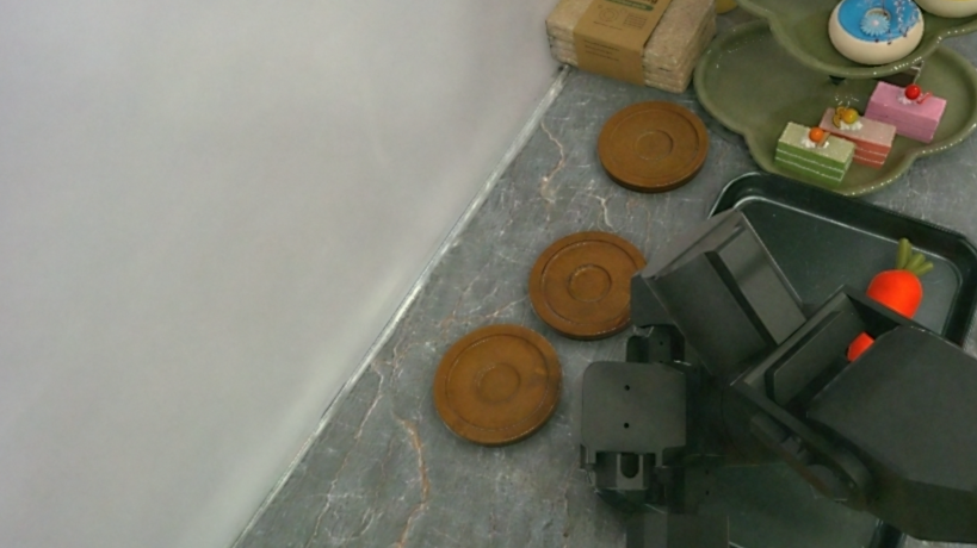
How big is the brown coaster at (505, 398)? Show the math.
Real span ≈ 11.2 cm
Edges: (433, 385), (563, 385)
Span in pixels = 563 - 433 = 130 px
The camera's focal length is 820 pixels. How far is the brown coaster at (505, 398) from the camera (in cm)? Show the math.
Depth = focal length × real span / span in pixels = 820 × 11.2 / 130 = 70.6 cm
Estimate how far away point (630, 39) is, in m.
0.82
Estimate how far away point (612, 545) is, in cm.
62.9
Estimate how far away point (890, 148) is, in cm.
78.6
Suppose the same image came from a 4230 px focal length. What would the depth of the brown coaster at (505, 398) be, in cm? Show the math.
Depth = focal length × real span / span in pixels = 4230 × 11.2 / 130 = 364.4 cm
